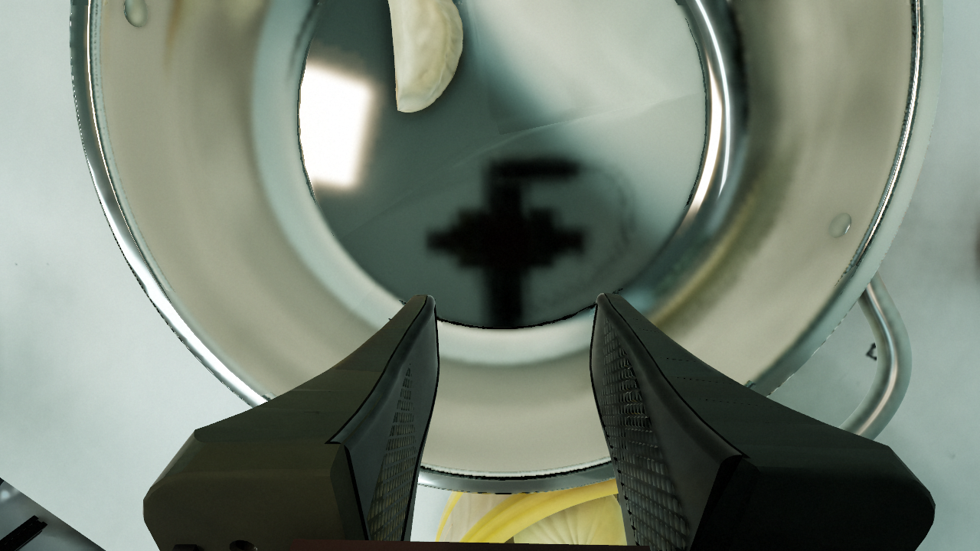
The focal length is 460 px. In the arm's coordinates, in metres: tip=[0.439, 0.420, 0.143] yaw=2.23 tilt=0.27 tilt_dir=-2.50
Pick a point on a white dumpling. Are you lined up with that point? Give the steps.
White dumpling: at (416, 69)
Where the gripper would land: (506, 251)
Gap right in the picture ≈ -0.038 m
Gap up in the picture ≈ 0.081 m
Picture right, in the arm's axes = (cos(yaw), sin(yaw)) = (cos(2.23), sin(2.23)) = (-0.612, 0.790)
Picture up, in the arm's axes = (-sin(yaw), cos(yaw)) = (-0.790, -0.612)
Move = gap right × picture right + gap up × picture up = -0.038 × (-0.612, 0.790) + 0.081 × (-0.790, -0.612) = (-0.041, -0.080) m
Target = tip + move = (0.439, 0.420) + (-0.041, -0.080) = (0.398, 0.340) m
Length of the move = √((-0.041)² + (-0.080)²) = 0.090 m
Lined up (within 0.02 m)? 0.090 ≥ 0.02, so no
